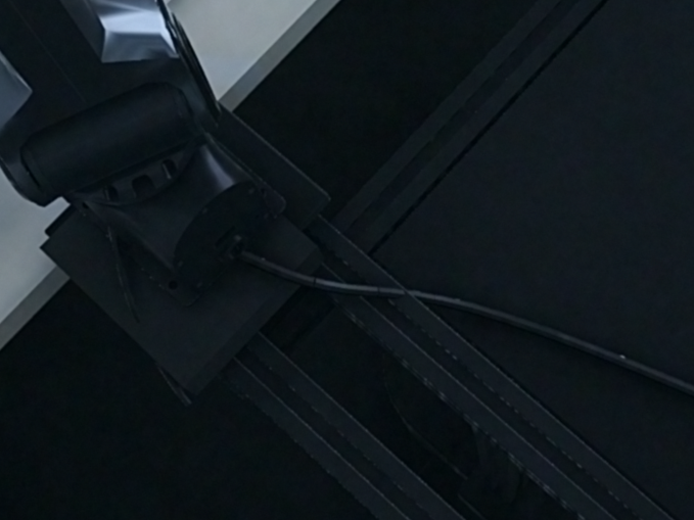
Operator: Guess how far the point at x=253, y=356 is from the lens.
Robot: About 27.1 inches
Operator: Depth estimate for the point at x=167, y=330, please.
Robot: About 26.1 inches
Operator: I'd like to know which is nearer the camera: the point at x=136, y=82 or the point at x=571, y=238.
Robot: The point at x=136, y=82
